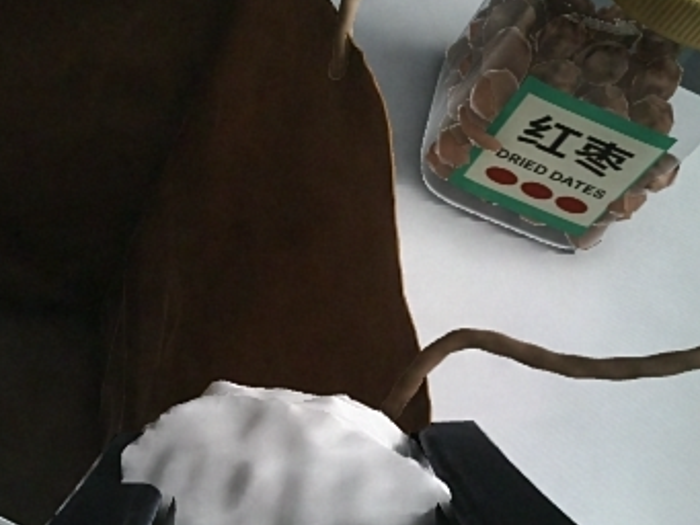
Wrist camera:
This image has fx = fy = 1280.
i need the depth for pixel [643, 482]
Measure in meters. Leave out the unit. 0.526
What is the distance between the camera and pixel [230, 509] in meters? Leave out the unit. 0.104
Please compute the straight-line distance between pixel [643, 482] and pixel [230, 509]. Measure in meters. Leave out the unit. 0.446
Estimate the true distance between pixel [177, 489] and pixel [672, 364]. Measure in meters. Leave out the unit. 0.094
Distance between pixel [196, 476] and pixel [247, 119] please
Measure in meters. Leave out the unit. 0.197
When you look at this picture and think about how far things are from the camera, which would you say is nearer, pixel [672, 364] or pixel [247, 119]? pixel [672, 364]
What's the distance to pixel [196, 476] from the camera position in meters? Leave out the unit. 0.106
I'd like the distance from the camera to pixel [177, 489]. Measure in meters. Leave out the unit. 0.106
